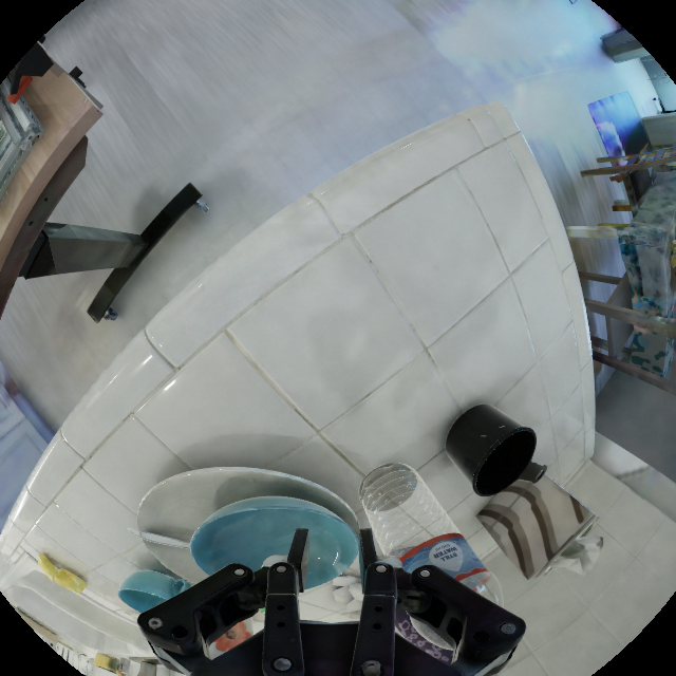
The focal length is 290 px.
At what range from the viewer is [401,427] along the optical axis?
248 mm

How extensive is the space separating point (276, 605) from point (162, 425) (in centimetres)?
17.9

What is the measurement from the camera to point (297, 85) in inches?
34.06

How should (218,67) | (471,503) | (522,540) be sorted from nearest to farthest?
(522,540), (471,503), (218,67)

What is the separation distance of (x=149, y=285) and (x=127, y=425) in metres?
0.988

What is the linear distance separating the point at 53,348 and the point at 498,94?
2.602 m

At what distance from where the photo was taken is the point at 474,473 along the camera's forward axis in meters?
0.207

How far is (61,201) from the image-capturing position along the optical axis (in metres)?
0.749

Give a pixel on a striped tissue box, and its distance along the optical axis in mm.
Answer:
(546, 508), 247 mm

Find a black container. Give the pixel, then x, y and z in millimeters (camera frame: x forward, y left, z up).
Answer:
(496, 465), at (252, -166, -133)

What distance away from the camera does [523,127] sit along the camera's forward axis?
1.101 m

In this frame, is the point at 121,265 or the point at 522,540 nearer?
the point at 522,540

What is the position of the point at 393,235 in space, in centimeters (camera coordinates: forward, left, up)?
(20.2, -4.1, 7.6)

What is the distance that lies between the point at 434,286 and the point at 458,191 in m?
0.084

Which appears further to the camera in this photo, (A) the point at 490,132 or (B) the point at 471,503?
(B) the point at 471,503

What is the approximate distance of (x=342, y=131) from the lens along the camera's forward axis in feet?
3.161

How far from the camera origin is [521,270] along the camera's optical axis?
23.6 cm

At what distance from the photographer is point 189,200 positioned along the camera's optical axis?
840mm

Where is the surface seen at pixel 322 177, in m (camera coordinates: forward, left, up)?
(1.003, 0.059, 0.615)
